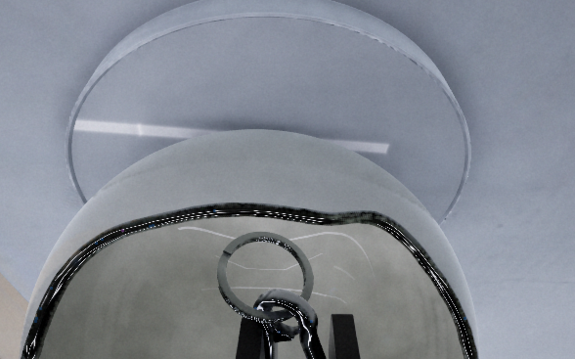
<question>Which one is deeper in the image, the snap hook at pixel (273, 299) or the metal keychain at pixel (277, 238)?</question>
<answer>metal keychain</answer>
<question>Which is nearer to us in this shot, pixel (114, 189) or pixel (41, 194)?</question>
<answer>pixel (114, 189)</answer>
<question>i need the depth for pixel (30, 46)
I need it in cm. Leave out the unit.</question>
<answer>12.6</answer>
